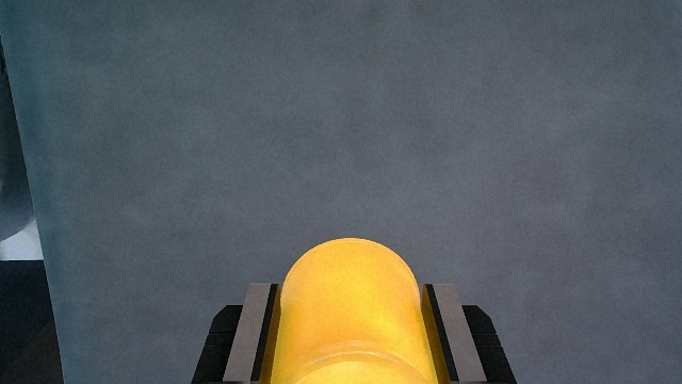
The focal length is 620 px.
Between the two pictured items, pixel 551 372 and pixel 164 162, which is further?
pixel 551 372

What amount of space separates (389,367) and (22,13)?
0.21 m

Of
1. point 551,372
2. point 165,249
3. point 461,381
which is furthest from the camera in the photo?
point 551,372

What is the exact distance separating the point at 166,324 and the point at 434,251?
0.12 metres

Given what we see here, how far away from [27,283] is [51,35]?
350mm

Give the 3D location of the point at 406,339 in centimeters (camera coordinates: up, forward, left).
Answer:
(-2.9, 12.1, -1.3)

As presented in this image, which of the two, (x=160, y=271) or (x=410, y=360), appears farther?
(x=160, y=271)

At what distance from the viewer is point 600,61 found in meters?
0.27

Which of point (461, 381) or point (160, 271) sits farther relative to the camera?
point (160, 271)

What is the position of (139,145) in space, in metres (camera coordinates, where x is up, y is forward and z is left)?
(0.019, 0.257, 0.084)

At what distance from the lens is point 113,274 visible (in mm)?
266

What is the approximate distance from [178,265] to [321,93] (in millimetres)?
96

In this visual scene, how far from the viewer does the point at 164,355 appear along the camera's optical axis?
0.903 feet

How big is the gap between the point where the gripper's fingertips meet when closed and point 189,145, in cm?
14.2

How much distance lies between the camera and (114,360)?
27.3 centimetres

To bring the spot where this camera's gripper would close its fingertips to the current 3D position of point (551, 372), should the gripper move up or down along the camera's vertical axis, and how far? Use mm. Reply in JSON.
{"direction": "down", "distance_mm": 55}

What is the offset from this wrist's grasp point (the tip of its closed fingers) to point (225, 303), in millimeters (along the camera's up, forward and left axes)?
(-17, 129, 54)

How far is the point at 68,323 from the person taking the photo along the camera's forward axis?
267mm

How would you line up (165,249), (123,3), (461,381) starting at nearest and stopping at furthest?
(461,381), (123,3), (165,249)

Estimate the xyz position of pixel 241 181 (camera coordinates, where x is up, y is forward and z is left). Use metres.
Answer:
(0.004, 0.265, 0.043)

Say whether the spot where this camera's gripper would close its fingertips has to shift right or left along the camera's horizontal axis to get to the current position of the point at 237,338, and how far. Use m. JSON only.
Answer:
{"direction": "left", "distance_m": 0.023}

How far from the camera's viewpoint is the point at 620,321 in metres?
0.30

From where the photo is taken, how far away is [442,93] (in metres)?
0.27

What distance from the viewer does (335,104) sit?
0.863 ft

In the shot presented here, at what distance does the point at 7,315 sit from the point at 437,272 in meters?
0.34

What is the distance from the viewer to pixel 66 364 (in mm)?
271

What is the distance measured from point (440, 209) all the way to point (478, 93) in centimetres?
5.4
